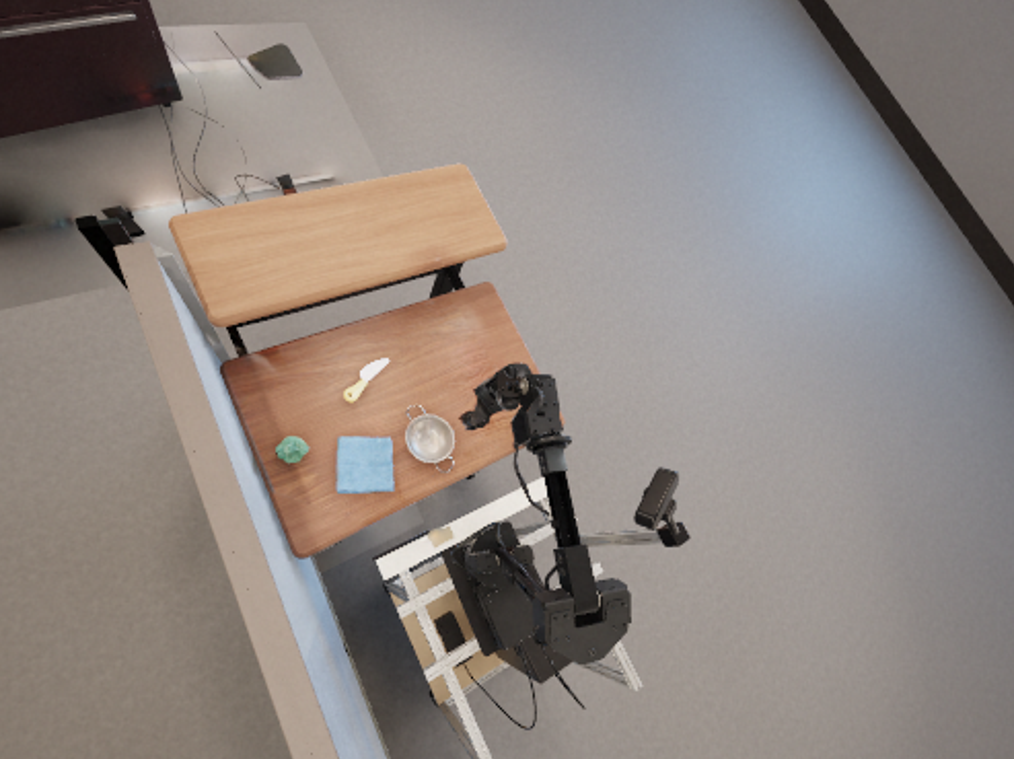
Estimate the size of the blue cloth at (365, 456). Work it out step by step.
Actual span ≈ 10.9 cm
Opposite edges: (365, 436), (365, 493)
Span in the image = 493 - 436 = 57 px
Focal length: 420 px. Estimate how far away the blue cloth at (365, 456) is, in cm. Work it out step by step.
Distance from the camera = focal length × actual span / span in the image = 420 × 10.9 / 57 = 80.3 cm
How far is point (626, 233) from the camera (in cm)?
202.4
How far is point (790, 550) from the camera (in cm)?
178.8
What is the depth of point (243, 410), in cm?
77.1
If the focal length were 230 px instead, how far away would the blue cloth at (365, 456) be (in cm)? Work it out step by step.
Distance from the camera = focal length × actual span / span in the image = 230 × 10.9 / 57 = 44.0 cm
